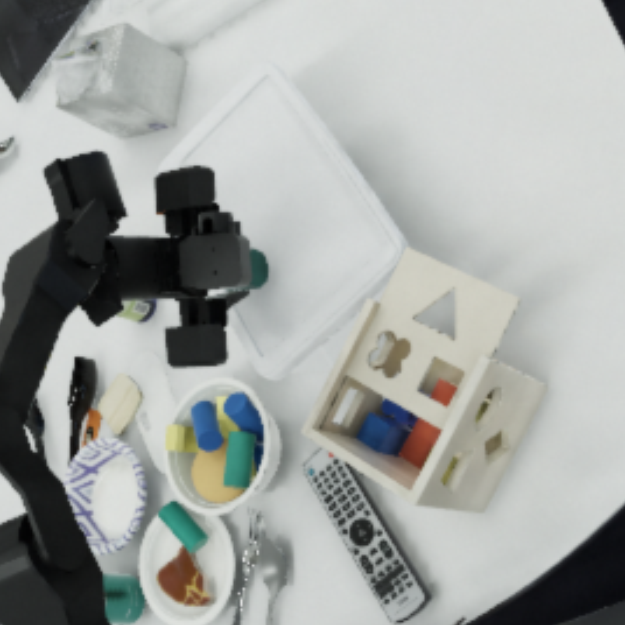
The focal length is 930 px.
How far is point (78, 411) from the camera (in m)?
1.189
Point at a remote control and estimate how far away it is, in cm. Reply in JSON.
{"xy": [381, 560], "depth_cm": 90.4}
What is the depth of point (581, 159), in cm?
92.3
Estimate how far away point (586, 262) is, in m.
0.893
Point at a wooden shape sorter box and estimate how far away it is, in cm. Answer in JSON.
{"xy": [418, 360], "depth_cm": 81.6}
